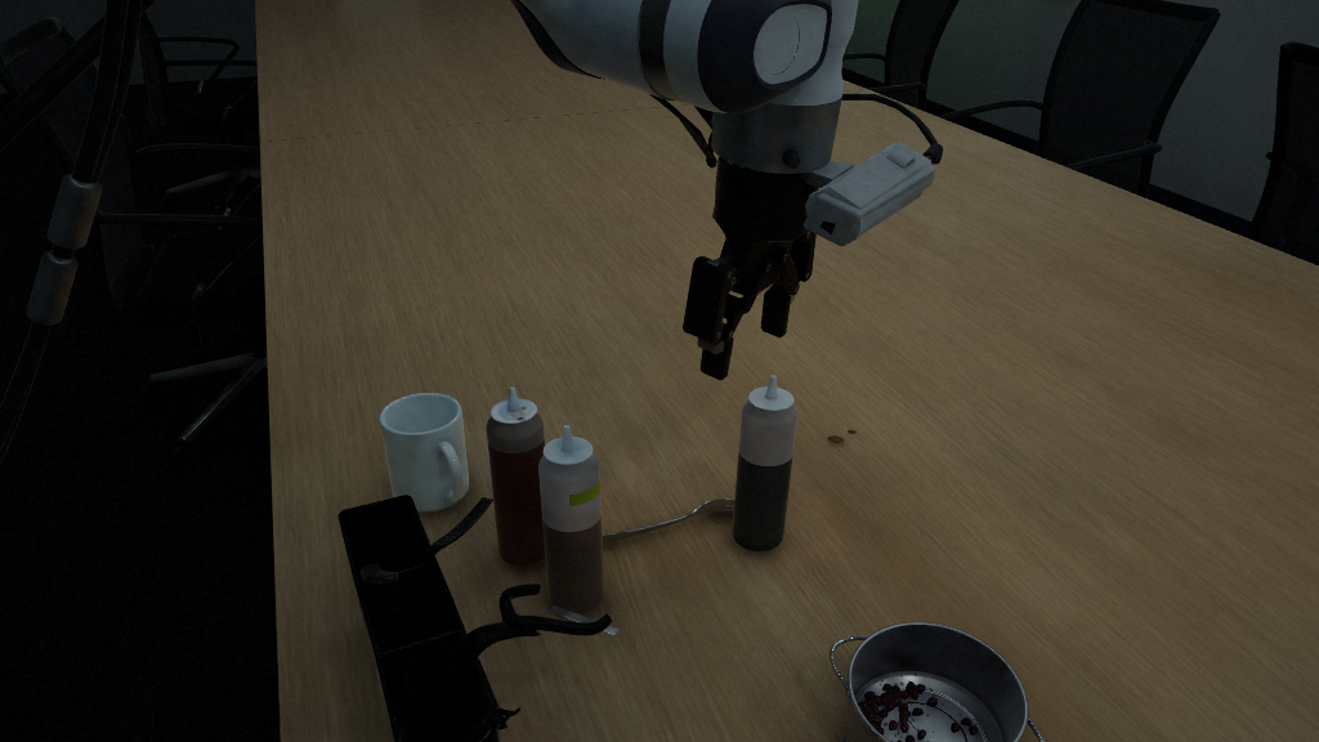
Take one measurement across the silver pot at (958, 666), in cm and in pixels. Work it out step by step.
True size ≈ 12.4 cm
Edge pixels: (841, 682), (1021, 682)
Apparent size = 1021 - 841 = 180 px
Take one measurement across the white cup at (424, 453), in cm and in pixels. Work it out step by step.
True size ≈ 11.6 cm
Edge pixels: (418, 392), (430, 511)
Apparent size = √((430 - 418)² + (511 - 392)²) = 120 px
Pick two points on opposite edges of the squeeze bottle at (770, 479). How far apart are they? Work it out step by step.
True size ≈ 4.6 cm
Edge pixels: (737, 475), (789, 482)
Apparent size = √((789 - 737)² + (482 - 475)²) = 52 px
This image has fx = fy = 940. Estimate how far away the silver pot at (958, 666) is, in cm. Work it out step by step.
Distance = focal length × true size / apparent size = 940 × 12.4 / 180 = 64.8 cm
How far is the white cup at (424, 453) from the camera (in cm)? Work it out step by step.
Distance = focal length × true size / apparent size = 940 × 11.6 / 120 = 90.9 cm
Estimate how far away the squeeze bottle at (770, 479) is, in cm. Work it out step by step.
Distance = focal length × true size / apparent size = 940 × 4.6 / 52 = 83.2 cm
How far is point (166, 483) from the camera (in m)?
2.198
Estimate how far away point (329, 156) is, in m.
1.953
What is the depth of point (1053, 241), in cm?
154.8
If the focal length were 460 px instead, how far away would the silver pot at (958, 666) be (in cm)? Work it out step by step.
Distance = focal length × true size / apparent size = 460 × 12.4 / 180 = 31.7 cm
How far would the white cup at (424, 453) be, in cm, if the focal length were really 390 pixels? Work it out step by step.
Distance = focal length × true size / apparent size = 390 × 11.6 / 120 = 37.7 cm
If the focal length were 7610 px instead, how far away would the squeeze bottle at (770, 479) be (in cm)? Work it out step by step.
Distance = focal length × true size / apparent size = 7610 × 4.6 / 52 = 673.2 cm
